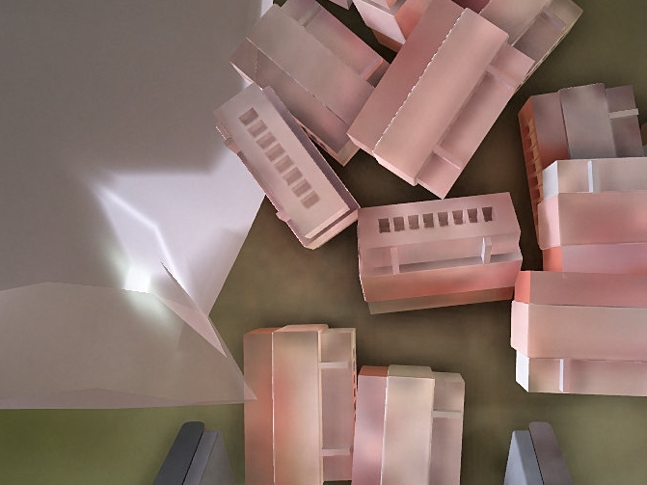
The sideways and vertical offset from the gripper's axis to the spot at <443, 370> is 1.6 centimeters right and 0.7 centimeters up.
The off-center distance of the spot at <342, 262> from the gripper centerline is 0.6 centimeters left.
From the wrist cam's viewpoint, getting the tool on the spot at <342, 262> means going up.
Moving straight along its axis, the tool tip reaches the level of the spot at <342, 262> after 3.1 centimeters.
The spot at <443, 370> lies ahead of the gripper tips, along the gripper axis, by 1.7 centimeters.
